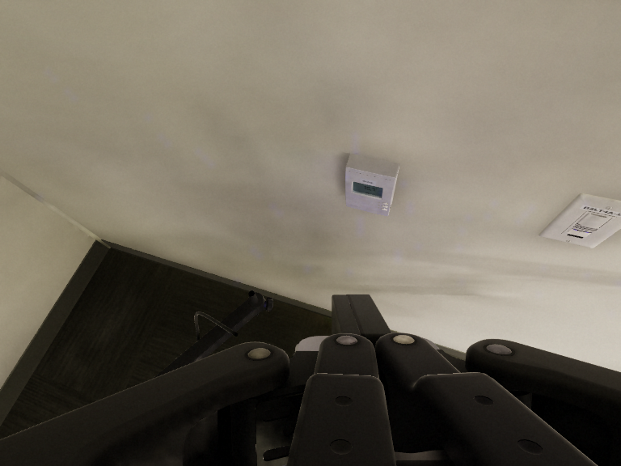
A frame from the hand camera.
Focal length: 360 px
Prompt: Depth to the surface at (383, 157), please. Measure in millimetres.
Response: 524 mm

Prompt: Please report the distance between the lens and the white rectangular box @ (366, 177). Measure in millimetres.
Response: 534 mm

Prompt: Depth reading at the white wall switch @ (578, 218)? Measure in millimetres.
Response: 492 mm

